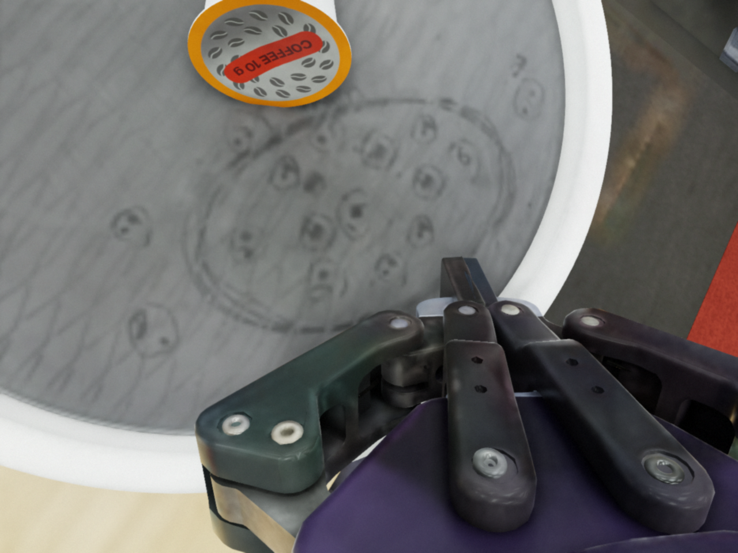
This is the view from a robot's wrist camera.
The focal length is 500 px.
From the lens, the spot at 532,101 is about 8.1 inches away.
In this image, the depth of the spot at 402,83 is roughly 7.7 inches.
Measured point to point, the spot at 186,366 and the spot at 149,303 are 0.9 inches apart.
